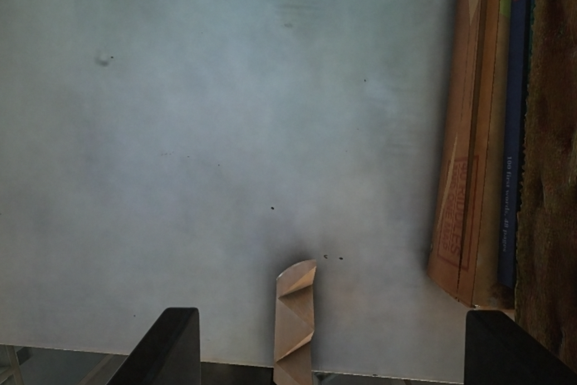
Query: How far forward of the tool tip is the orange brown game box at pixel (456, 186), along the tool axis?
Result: 10.1cm in the pointing direction.
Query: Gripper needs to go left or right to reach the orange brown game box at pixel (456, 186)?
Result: Hmm, right.
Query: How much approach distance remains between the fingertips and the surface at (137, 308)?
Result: About 11.9cm along the axis.
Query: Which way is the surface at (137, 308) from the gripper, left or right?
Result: For the surface at (137, 308), it's left.
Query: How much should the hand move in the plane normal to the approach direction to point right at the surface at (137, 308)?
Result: Move 10.9cm left and 5.8cm down.
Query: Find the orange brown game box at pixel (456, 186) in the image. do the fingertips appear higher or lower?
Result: In the image, the fingertips appear lower than the orange brown game box at pixel (456, 186).
